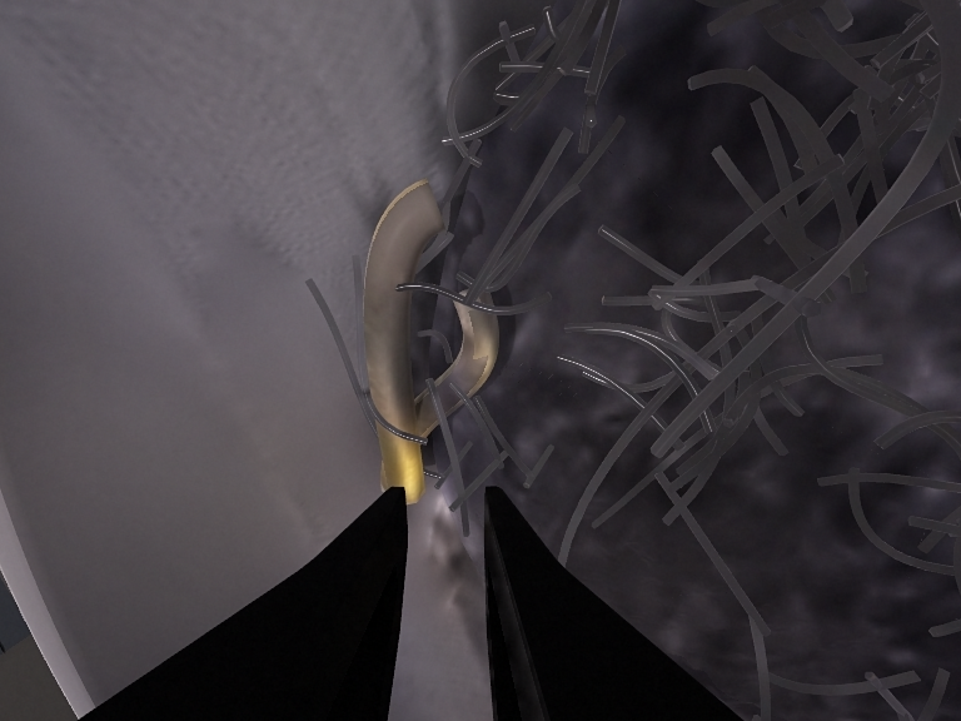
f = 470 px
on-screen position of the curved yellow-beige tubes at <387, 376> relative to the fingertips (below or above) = above
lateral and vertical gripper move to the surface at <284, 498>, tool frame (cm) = 4.5 to the left, then 1.8 down
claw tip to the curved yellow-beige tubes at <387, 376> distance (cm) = 3.8
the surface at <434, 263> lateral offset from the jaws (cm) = 0.5 to the left
